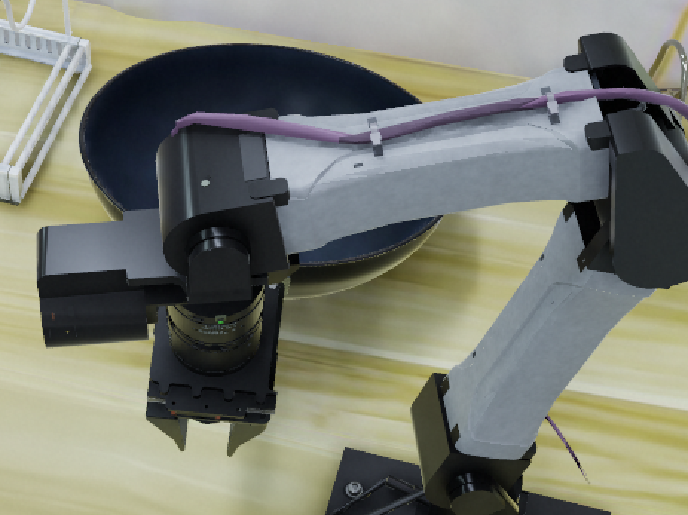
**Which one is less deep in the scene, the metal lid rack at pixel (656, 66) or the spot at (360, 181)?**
the spot at (360, 181)

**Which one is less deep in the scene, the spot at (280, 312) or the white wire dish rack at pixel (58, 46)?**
the spot at (280, 312)

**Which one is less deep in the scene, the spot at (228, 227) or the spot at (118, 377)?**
the spot at (228, 227)

